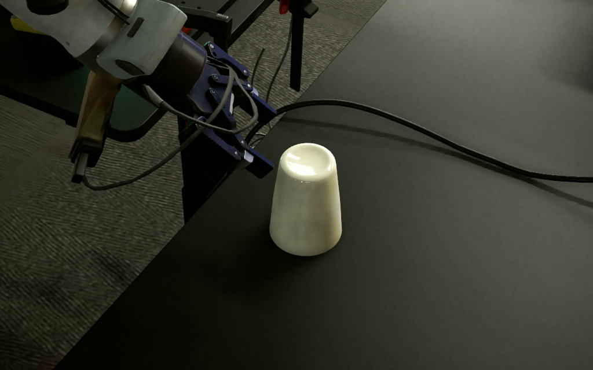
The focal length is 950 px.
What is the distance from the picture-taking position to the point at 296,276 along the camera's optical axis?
3.358ft

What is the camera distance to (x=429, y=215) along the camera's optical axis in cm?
109.4

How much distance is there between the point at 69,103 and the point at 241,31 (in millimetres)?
267

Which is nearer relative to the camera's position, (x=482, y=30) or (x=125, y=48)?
(x=125, y=48)

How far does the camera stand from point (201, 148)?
2.970 feet

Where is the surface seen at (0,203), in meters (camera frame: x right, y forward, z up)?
(-0.656, 2.110, -0.040)

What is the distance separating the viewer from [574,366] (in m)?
0.95

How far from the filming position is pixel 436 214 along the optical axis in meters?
1.09

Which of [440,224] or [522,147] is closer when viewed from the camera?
[440,224]

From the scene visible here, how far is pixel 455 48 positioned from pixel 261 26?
1.36 metres

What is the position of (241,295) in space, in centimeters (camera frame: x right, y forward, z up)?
(-5.8, 100.3, -11.6)

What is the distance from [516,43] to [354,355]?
59.6 cm

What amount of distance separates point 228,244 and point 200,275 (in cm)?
5.4

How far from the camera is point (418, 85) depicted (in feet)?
4.16

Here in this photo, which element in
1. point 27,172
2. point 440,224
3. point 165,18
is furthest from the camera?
point 27,172

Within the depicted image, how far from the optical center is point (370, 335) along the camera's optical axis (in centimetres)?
96.9

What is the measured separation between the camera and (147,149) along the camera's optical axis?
88.56 inches
